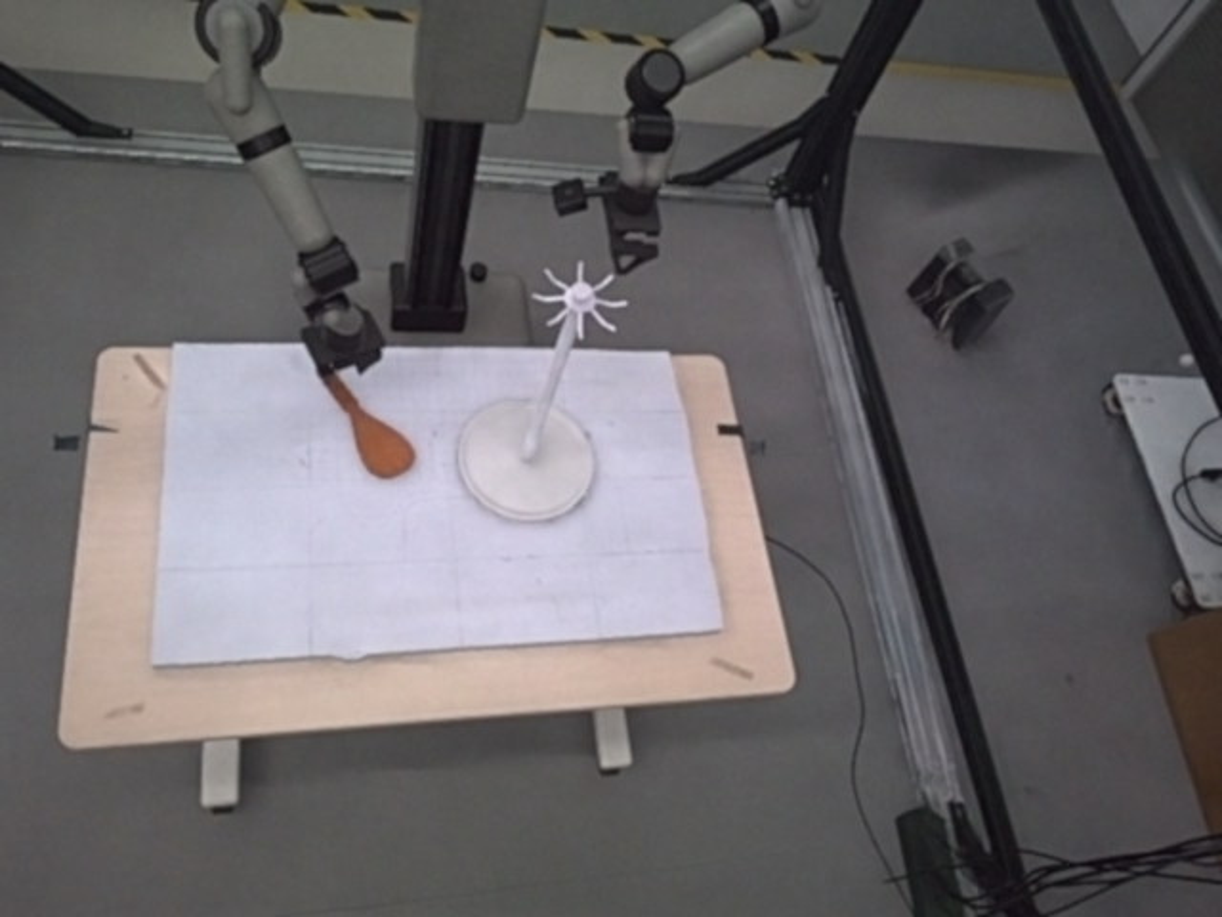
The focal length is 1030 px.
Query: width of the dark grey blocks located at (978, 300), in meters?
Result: 0.22m
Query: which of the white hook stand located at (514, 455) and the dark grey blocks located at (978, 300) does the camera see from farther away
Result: the dark grey blocks
